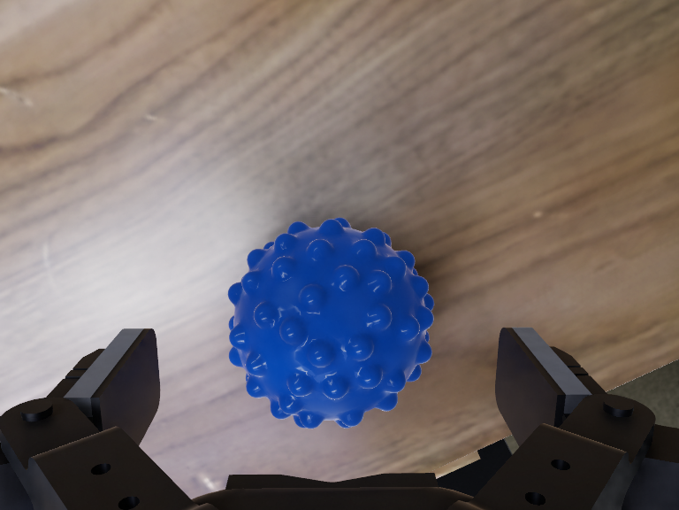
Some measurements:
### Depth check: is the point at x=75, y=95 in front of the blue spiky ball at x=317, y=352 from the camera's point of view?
no

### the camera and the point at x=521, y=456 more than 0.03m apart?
yes

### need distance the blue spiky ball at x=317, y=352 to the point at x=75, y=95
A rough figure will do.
0.12m

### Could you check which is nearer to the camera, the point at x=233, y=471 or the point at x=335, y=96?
the point at x=335, y=96

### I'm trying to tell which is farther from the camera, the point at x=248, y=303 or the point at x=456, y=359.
the point at x=456, y=359

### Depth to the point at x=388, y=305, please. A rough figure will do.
0.16m

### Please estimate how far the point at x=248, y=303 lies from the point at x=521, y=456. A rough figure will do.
0.10m

